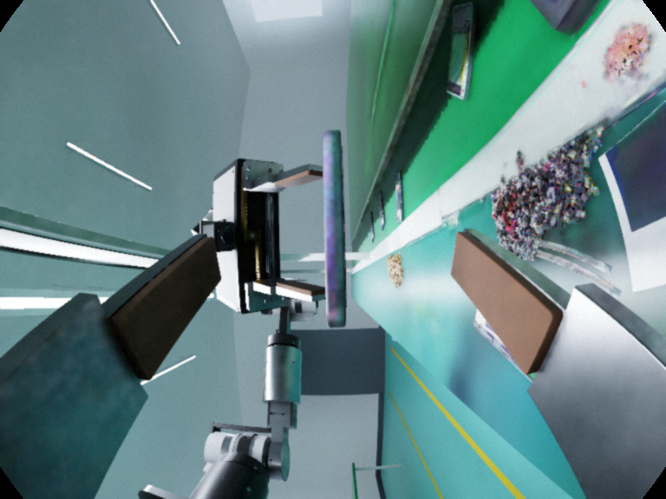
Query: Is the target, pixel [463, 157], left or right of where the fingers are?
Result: Right.
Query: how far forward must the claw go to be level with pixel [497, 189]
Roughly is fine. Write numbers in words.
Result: Eight inches.
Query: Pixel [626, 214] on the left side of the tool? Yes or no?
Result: No.
